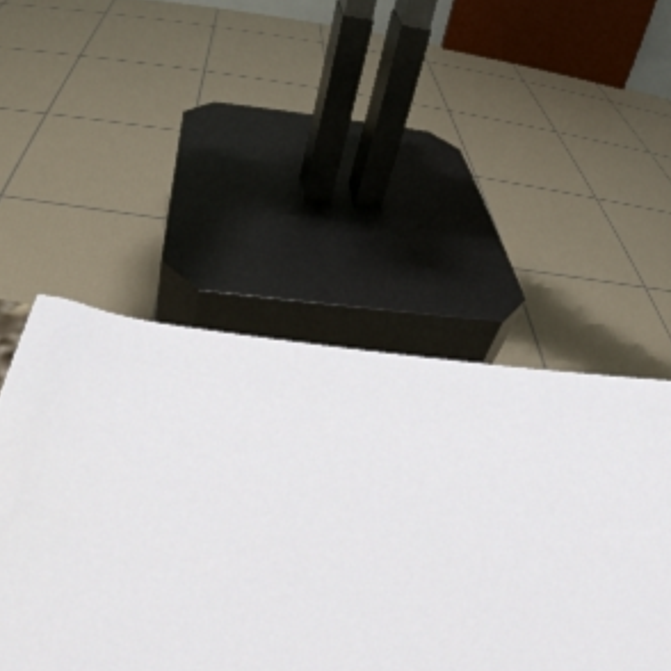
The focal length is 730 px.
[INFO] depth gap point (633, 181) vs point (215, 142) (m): 0.88
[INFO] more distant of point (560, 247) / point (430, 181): point (560, 247)
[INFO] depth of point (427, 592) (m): 0.16
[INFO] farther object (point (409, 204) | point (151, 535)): point (409, 204)
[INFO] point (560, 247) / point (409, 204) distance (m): 0.67
